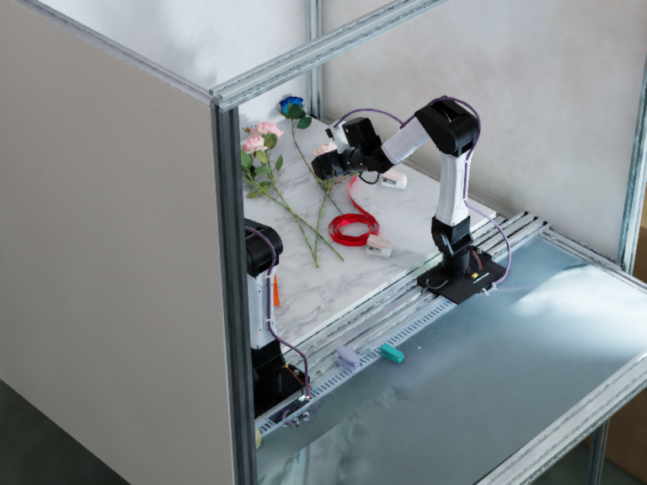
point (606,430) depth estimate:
3.66 meters
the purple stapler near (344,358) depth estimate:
3.03 meters
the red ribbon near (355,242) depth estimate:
3.40 meters
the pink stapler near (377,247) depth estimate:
3.36 meters
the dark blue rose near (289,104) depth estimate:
3.81 meters
